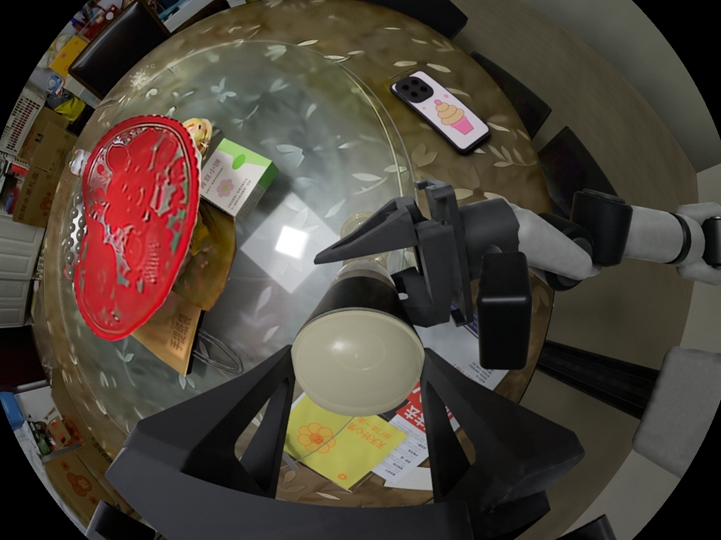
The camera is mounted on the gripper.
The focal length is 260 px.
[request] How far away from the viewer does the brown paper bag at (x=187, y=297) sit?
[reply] 31.9cm.
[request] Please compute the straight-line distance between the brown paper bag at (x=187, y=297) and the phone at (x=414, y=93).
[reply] 46.4cm.
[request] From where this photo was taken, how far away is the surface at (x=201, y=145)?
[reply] 33.2cm.
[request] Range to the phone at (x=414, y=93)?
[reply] 35.1cm.
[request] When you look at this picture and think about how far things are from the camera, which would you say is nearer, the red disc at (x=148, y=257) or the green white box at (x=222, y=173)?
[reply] The red disc.
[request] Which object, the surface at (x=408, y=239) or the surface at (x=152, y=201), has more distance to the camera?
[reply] The surface at (x=152, y=201).
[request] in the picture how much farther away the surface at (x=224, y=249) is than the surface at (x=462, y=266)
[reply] 16.1cm.
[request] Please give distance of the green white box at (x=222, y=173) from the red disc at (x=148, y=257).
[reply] 15.1cm.
